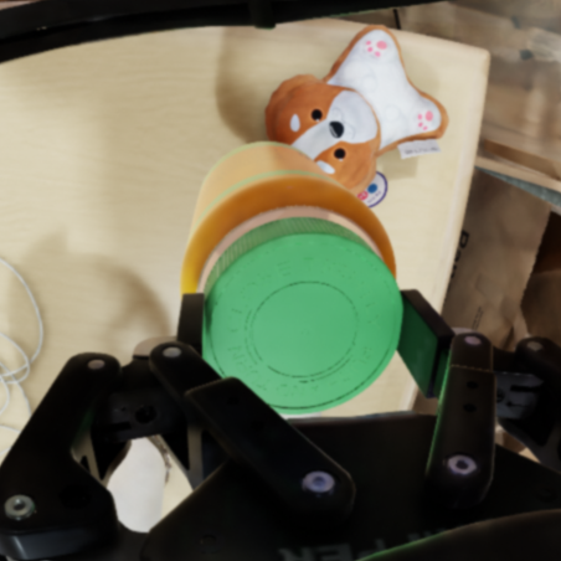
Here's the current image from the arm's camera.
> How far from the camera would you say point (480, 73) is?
Around 15.6 in.
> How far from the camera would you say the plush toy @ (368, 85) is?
Around 13.4 in.
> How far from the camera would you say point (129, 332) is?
Around 18.3 in.
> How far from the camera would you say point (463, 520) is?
Around 2.9 in.
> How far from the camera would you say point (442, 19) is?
Around 41.6 in.
